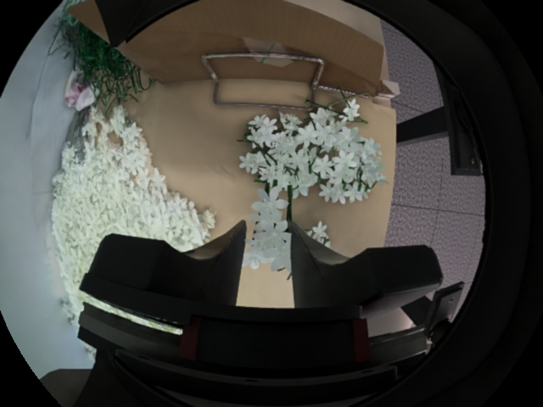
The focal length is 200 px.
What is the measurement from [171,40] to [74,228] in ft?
1.070

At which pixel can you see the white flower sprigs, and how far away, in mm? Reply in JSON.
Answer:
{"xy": [282, 254], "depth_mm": 140}

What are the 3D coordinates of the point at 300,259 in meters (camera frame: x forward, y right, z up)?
(0.102, 0.015, -0.030)

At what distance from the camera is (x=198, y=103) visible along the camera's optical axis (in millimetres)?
259

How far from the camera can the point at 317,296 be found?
0.068 metres

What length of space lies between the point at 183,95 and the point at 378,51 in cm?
26.9

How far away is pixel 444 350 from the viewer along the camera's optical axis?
0.008 metres

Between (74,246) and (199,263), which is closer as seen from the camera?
(199,263)

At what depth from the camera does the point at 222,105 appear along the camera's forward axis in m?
0.255

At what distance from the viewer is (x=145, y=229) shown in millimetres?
249

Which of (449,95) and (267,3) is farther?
(449,95)

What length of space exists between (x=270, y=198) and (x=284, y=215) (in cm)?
14.4

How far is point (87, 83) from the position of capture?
0.230 metres

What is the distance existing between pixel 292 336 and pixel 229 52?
9.54 inches

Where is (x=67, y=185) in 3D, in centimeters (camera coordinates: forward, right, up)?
(24.4, -39.4, 3.5)

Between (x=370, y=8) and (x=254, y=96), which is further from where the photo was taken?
(x=254, y=96)

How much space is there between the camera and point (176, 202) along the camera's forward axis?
268 millimetres

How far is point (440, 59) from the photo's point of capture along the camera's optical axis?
0.8cm
